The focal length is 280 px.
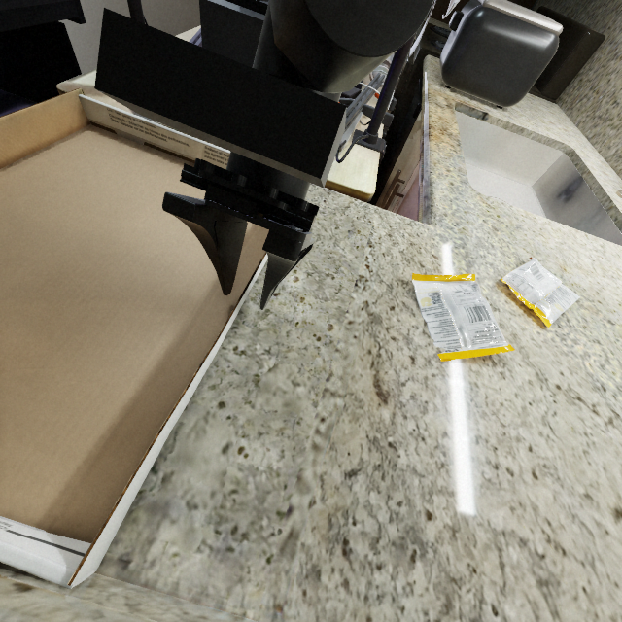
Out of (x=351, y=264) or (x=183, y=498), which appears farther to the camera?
(x=351, y=264)

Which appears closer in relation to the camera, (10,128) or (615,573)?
(615,573)

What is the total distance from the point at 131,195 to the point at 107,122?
0.14 m

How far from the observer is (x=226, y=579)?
0.17m

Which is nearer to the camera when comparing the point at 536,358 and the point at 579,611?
the point at 579,611

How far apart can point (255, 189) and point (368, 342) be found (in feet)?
0.63

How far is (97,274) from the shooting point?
26.8 centimetres

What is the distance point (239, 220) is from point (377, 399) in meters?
0.20

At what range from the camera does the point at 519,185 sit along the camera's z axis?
3.287 ft

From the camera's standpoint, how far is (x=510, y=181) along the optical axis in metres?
1.00

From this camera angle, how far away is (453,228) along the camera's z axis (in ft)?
1.52

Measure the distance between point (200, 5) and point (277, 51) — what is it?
0.53 metres

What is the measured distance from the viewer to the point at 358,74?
0.418 ft

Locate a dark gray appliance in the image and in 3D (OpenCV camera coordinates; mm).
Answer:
[521, 37], at (599, -778, 804)

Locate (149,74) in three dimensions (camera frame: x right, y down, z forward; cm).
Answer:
(-5.8, -8.5, 10.2)

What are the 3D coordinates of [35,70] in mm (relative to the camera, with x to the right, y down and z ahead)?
(-1252, -1093, 1284)

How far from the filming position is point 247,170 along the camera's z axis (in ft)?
0.57

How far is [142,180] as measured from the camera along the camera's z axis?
356mm
